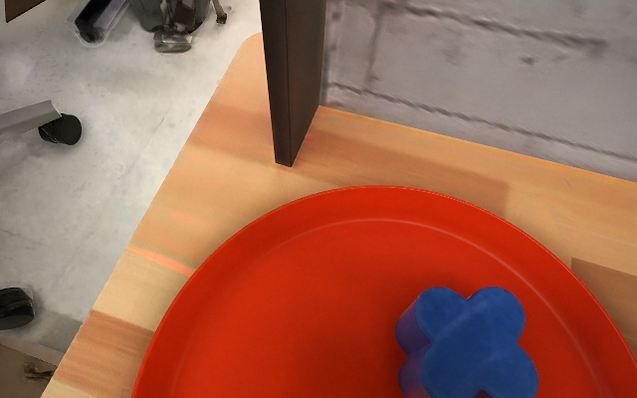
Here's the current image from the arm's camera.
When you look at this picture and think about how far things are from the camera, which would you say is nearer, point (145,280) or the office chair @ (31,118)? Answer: In this photo, of point (145,280) and the office chair @ (31,118), the one closer to the camera is point (145,280).
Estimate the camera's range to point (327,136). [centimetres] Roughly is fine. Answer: The distance between the lens and point (327,136) is 22cm.
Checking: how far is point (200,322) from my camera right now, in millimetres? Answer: Point (200,322) lies at roughly 171mm from the camera.
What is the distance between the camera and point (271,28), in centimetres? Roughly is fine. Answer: The camera is separated from point (271,28) by 14cm.
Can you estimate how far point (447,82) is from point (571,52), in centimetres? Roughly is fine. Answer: Taking depth into account, point (571,52) and point (447,82) are 5cm apart.
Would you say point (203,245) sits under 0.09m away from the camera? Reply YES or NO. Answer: NO
